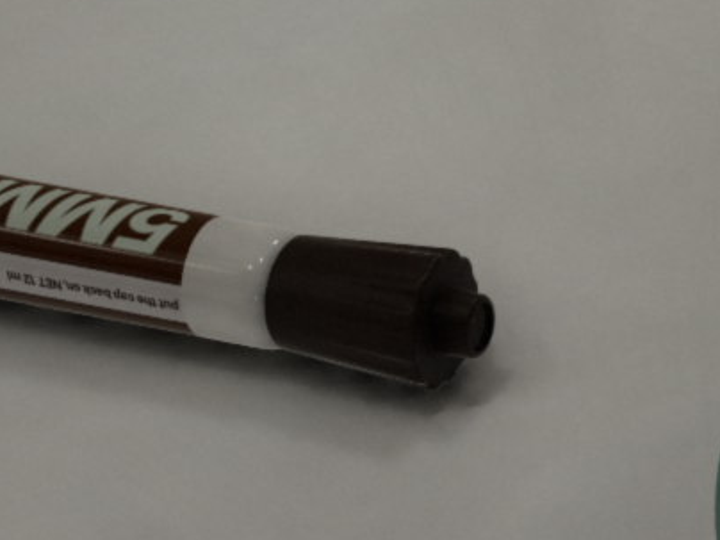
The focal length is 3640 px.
1. please estimate depth for point <378, 515>
Answer in centimeters. Answer in JSON.
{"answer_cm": 46.3}
2. Please report the distance between the lens and point <36, 414>. Answer in centimeters. Answer in JSON.
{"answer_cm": 49.3}
3. How far away does point <255, 195> sit from the point where this was shot in centimeters? Answer in JSON.
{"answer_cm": 53.8}
4. depth of point <68, 450>
Answer in centimeters. Answer in JSON.
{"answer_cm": 48.5}
5. How far from point <378, 515> is point <444, 286> in centimeters? Answer in JSON.
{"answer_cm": 3.5}
6. What's the depth to point <444, 286> in centimeters? Answer in JSON.
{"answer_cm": 48.0}
7. Estimate how far from the lens point <407, 476> is. Answer in centimeters. Answer in JSON.
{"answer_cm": 47.0}
8. how far away is point <98, 366> from the camera in this shot
Answer in centimeters. Answer in JSON.
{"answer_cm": 50.2}
